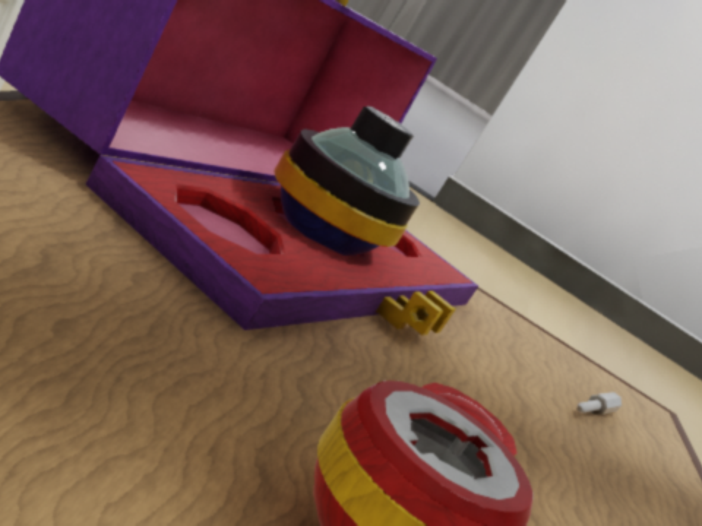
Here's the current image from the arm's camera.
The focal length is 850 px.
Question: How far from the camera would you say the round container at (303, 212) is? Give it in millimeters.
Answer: ~450 millimeters

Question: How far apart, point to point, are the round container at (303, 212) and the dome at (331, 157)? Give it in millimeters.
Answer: ~33 millimeters

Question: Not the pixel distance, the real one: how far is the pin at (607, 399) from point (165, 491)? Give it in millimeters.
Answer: ~351 millimeters

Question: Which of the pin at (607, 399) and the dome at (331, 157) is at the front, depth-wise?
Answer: the dome

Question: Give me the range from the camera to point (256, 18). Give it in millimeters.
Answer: ~543 millimeters

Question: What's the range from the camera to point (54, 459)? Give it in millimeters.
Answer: ~222 millimeters

